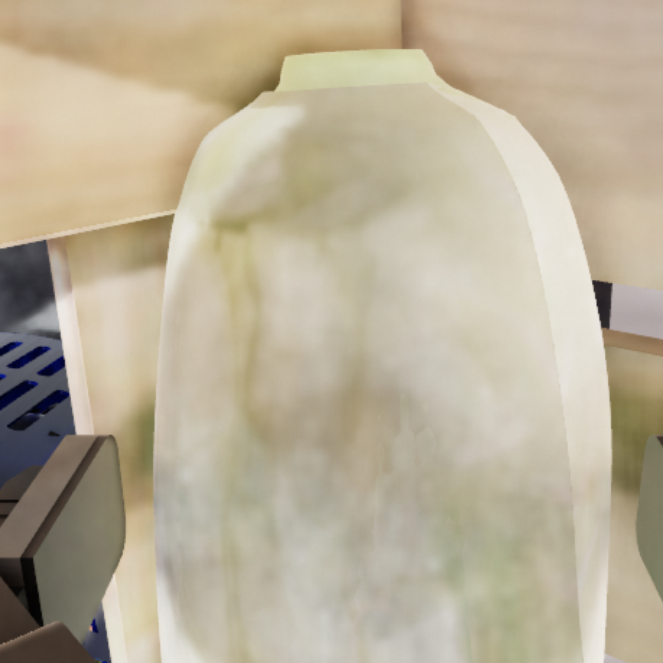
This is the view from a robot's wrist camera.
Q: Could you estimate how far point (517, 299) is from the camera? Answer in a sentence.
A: It's roughly 11.0 cm from the lens.
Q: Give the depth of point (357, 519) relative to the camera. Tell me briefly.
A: Around 11.2 cm.
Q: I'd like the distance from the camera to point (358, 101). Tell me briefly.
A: Approximately 11.9 cm.
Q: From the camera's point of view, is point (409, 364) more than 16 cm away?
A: no
